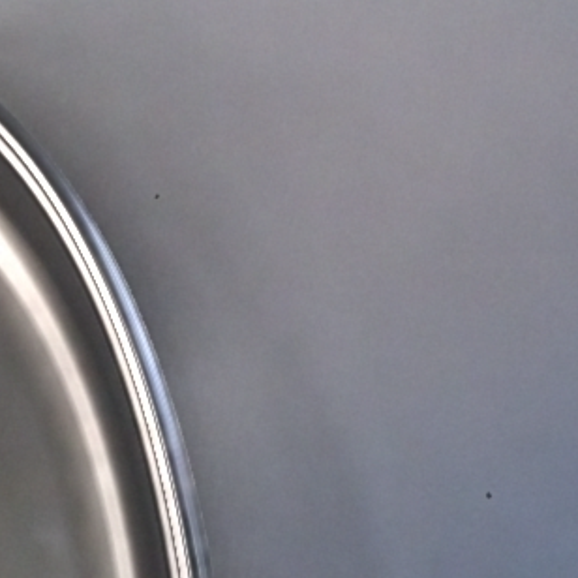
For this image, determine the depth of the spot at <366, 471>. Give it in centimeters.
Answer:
Looks like 10.7 cm.
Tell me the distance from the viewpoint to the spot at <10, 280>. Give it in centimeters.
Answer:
Around 13.5 cm.
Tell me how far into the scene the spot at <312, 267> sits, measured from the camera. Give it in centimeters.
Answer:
It's about 11.7 cm away.
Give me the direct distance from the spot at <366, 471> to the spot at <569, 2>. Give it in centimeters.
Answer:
Approximately 6.4 cm.
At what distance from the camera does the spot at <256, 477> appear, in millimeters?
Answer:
Depth: 112 mm.
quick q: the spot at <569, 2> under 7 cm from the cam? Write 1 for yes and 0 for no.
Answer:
0
